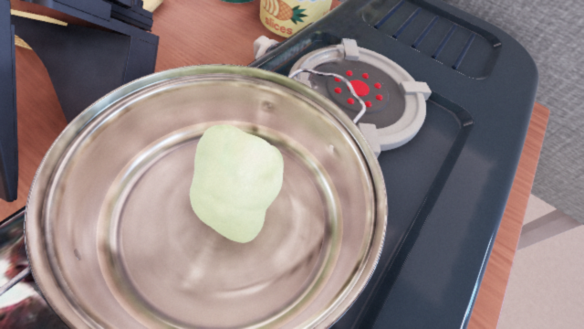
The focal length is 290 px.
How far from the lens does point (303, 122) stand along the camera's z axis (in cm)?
12.1

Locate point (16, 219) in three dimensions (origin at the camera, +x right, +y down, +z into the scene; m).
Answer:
(-0.099, 0.020, 0.105)

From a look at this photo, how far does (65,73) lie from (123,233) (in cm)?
11.9

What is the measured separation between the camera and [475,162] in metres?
0.153

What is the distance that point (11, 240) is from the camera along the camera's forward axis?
0.329 feet

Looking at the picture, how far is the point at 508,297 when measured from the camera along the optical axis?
90.6 centimetres

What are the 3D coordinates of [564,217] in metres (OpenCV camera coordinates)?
(0.316, 0.061, 0.337)

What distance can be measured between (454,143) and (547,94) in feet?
0.613

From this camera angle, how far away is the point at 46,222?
0.242 ft

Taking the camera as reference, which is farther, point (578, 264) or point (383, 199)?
point (578, 264)

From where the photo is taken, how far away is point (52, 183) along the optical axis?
0.080 m

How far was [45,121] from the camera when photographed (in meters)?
0.182

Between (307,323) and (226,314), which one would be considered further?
(226,314)

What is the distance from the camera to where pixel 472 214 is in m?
0.134

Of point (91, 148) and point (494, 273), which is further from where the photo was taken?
point (494, 273)

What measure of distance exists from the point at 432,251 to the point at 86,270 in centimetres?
12.2

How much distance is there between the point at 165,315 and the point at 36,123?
0.166m

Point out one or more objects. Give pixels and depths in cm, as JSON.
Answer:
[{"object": "green toy broccoli", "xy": [245, 177], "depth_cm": 8.5}]
